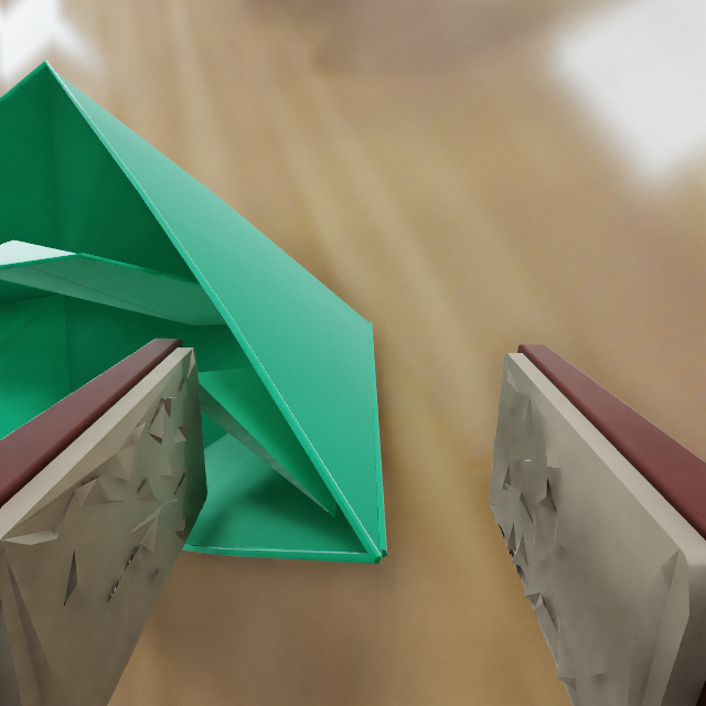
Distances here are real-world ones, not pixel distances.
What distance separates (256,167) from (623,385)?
111mm

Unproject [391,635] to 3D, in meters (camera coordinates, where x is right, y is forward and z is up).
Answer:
(0.007, 0.095, -0.052)

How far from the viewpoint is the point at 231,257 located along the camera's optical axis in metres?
0.075

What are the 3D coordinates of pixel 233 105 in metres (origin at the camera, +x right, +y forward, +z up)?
(-0.037, 0.161, 0.077)

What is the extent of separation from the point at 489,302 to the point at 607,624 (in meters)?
0.075

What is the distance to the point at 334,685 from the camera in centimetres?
9.7

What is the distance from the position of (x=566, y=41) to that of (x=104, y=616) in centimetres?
13.6

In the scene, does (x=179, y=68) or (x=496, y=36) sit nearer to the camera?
(x=496, y=36)

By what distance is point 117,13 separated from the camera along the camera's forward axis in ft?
0.692

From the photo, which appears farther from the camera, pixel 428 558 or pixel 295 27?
pixel 295 27

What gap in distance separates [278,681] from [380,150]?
0.121 m

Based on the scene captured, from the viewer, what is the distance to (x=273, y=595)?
0.354 ft

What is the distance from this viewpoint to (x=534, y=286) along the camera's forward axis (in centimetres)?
10.3

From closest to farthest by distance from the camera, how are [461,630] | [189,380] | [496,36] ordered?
[189,380] → [461,630] → [496,36]

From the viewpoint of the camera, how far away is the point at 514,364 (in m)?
0.062

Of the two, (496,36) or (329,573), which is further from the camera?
(496,36)

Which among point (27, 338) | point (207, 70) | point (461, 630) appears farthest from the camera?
point (207, 70)

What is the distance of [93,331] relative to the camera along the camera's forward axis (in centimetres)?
14.9

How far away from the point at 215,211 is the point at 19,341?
0.297 ft

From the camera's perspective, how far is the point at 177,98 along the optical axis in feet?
0.574

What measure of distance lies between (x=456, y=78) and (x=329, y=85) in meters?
0.038

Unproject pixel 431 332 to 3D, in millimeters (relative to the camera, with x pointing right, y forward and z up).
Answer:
(17, 110, 4)

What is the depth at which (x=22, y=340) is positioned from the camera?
0.484ft
